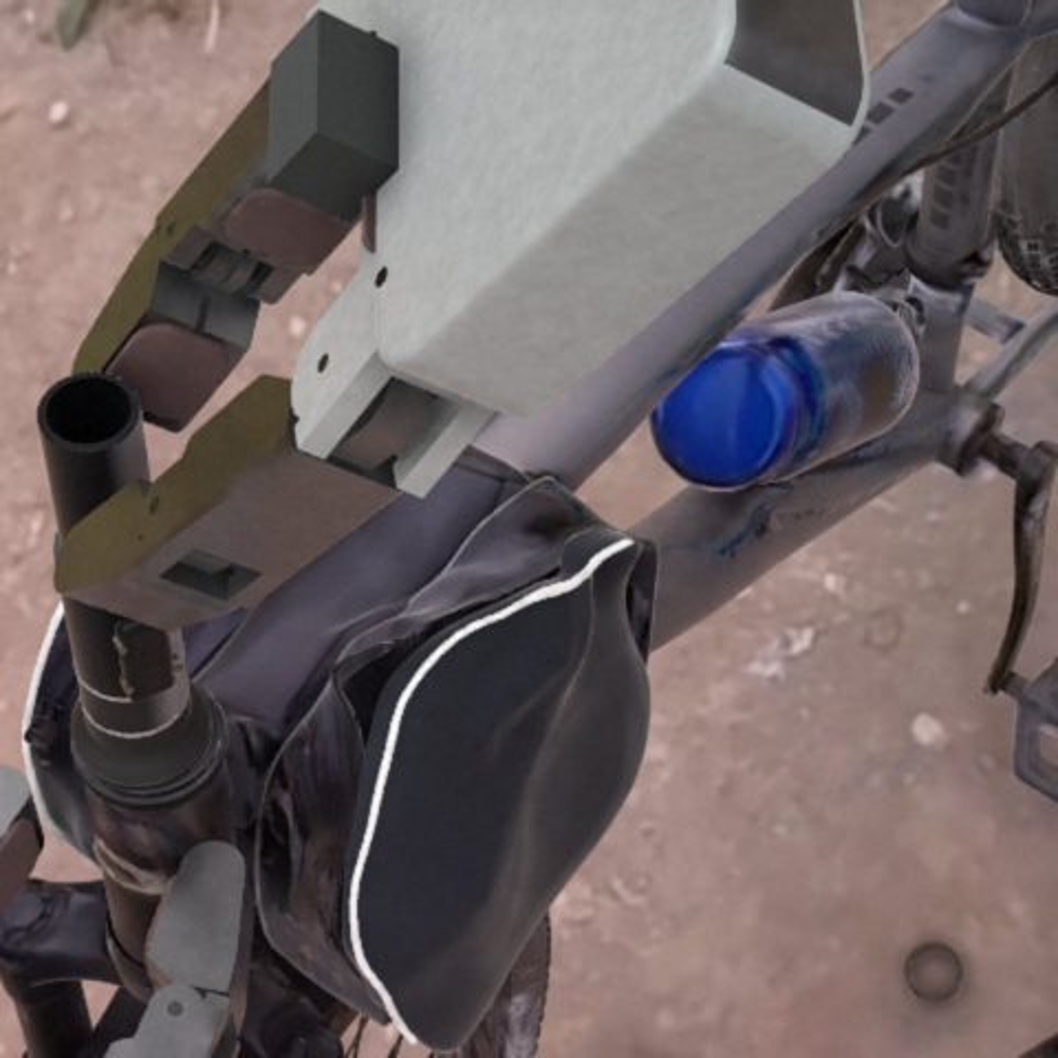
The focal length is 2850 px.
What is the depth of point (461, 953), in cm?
97.7
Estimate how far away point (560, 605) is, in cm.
95.1
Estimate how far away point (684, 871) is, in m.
1.730
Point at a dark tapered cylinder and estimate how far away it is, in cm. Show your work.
Location: (164, 743)
Endpoints: (75, 745), (211, 723)
Span in the image = √((211 - 75)² + (745 - 723)²) = 138 px
Physical span ≈ 4.4 cm
Depth = focal length · physical span / span in the image = 2850 · 4.4 / 138 = 90.9 cm
